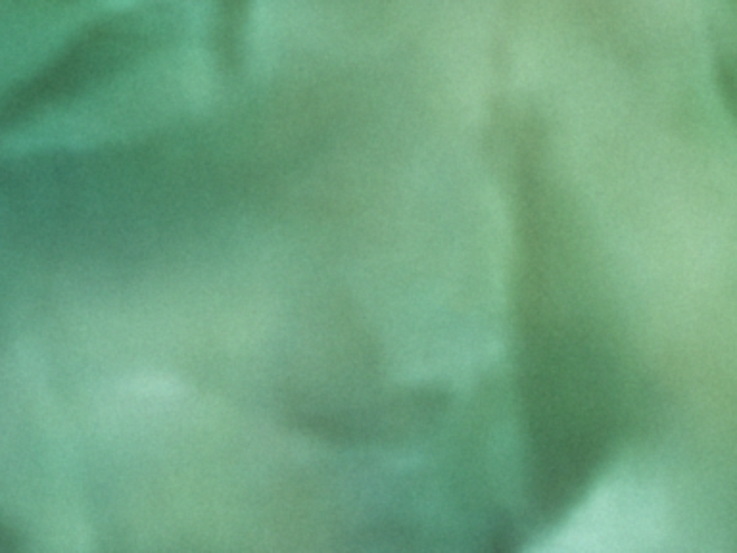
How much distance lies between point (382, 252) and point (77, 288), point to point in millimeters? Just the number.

59

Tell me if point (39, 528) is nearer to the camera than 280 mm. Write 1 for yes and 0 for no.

0

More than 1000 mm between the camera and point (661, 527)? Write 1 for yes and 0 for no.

0

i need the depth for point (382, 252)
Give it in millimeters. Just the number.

670

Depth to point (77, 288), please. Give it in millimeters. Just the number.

658

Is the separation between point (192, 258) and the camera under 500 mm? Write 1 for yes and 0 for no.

0

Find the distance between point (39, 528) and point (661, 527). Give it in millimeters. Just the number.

115

